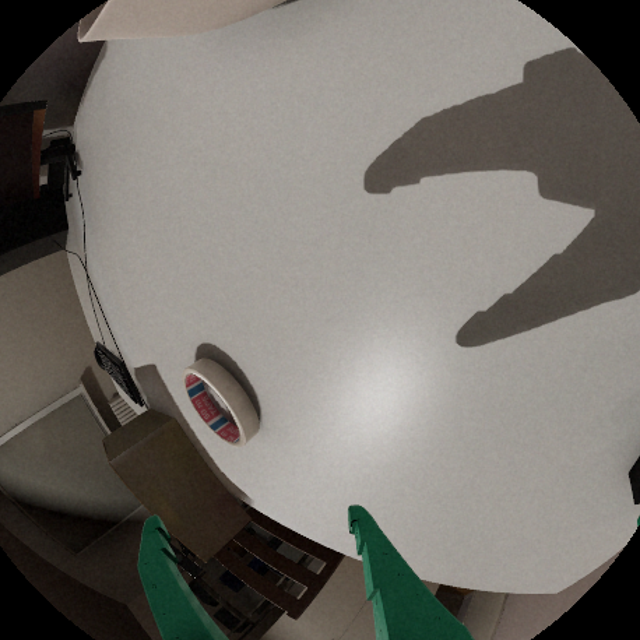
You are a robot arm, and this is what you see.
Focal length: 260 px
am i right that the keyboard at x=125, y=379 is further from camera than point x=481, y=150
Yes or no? yes
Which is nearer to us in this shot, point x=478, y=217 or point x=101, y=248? point x=478, y=217
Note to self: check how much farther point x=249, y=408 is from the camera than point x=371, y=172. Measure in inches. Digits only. 4.4
